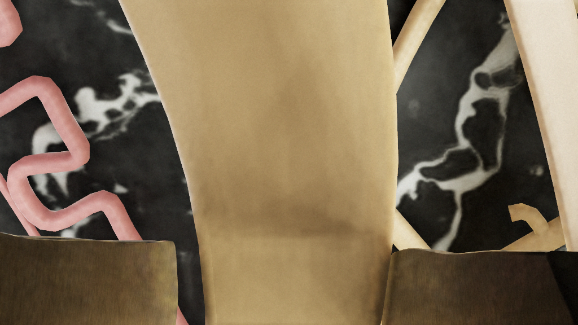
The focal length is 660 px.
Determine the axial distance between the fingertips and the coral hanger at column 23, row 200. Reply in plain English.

The approach-axis offset between the TCP and the coral hanger at column 23, row 200 is 87 mm.

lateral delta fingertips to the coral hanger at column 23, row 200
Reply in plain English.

The lateral shift required before the jaws line up with the coral hanger at column 23, row 200 is 80 mm to the left.

